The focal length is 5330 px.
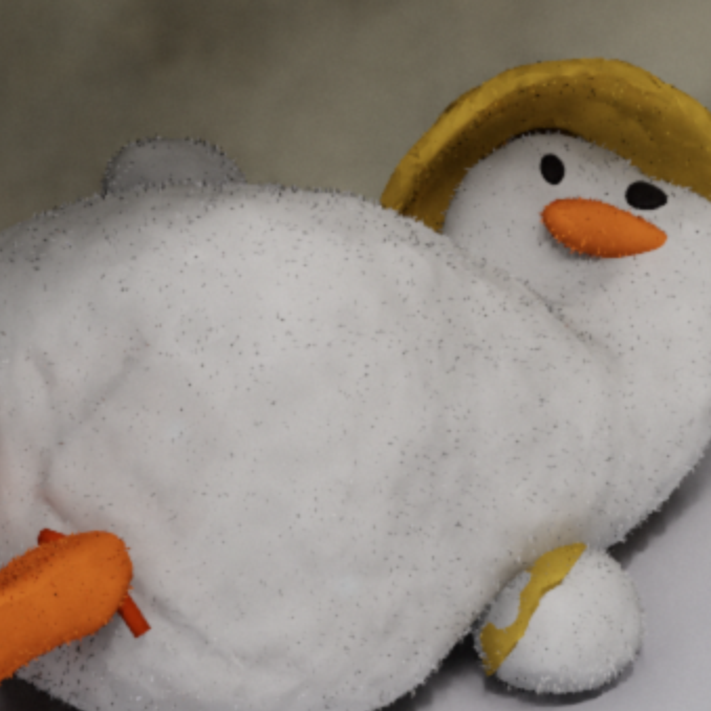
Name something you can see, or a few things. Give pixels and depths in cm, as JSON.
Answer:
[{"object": "white plush duck", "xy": [395, 456], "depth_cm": 67.8}]

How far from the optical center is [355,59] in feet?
2.62

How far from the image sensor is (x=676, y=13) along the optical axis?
82.6 cm

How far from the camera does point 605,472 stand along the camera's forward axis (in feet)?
2.33

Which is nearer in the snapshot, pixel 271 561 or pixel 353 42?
pixel 271 561

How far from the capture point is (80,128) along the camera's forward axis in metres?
0.78

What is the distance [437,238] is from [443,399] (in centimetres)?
3.1

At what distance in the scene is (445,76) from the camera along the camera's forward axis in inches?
31.88

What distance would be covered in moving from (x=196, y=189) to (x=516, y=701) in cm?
8.2

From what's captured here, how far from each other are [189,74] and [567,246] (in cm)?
7.7

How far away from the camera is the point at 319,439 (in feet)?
2.21

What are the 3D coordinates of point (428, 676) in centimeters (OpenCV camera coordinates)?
(1.0, 4.2, 70.1)

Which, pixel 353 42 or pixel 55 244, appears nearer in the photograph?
pixel 55 244

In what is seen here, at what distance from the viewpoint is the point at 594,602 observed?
70.3cm

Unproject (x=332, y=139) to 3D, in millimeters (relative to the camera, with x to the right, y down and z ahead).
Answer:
(-3, -33, 805)

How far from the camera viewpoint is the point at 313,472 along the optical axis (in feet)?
2.21

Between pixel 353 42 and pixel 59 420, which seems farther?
pixel 353 42

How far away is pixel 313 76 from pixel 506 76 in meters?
0.06
